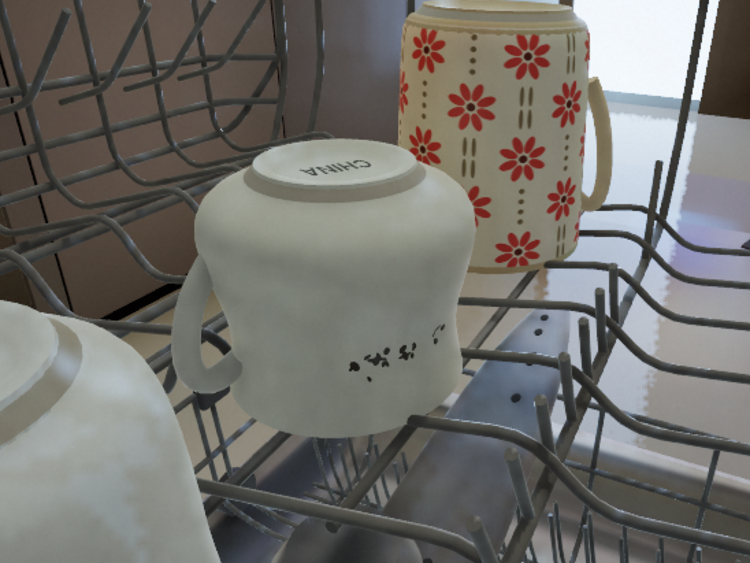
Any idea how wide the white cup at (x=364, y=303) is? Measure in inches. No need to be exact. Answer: around 3 in
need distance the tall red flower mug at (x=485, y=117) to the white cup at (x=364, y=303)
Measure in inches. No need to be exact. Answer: around 4 in
